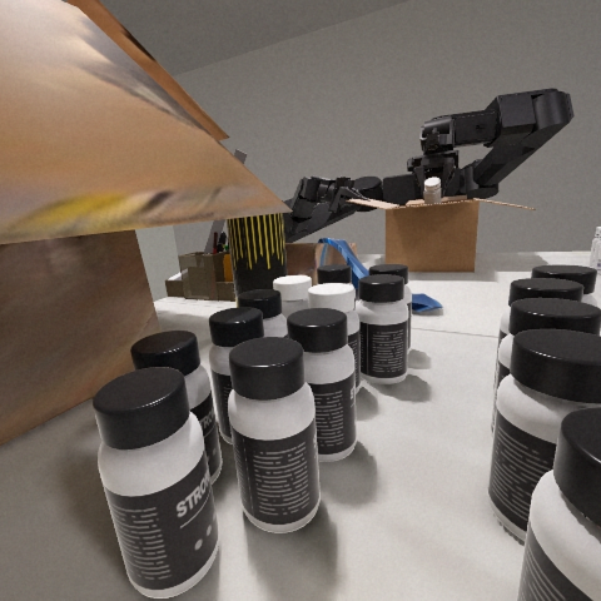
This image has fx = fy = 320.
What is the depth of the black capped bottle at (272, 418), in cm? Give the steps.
Physical size ~ 10.7 cm
Endpoints: (263, 336), (285, 533)
Size in pixels = sqrt((285 - 263)**2 + (533 - 336)**2) = 198 px
Distance = focal length * physical size / size in pixels = 320 * 10.7 / 198 = 17.3 cm
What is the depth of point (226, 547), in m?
0.175
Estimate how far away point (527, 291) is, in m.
0.234
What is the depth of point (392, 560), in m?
0.160
